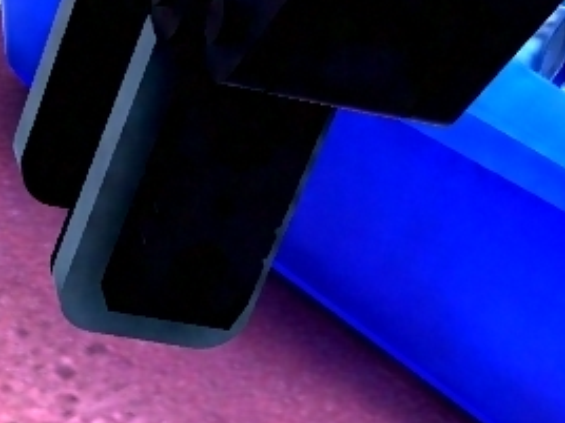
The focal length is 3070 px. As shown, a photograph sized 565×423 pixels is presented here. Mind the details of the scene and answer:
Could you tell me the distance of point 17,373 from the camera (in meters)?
0.447

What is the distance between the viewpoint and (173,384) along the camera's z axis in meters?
0.446

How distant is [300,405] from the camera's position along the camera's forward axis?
44.3 cm

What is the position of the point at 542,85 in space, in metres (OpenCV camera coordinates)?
(0.033, -0.016, 0.389)

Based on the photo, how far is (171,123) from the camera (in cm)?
32.0

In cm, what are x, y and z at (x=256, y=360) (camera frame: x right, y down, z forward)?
(-0.4, 2.2, 45.0)

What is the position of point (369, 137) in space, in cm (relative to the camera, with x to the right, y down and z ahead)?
(1.2, -1.0, 42.4)

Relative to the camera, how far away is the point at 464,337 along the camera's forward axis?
42.9 cm

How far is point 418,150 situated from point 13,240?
81 millimetres

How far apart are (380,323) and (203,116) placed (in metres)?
0.134

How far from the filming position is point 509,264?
1.353 feet

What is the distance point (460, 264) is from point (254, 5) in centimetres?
13.8

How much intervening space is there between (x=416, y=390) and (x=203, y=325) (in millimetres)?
117

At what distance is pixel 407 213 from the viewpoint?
1.397 feet

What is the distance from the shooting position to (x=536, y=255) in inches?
16.01

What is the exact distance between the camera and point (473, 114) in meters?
0.385
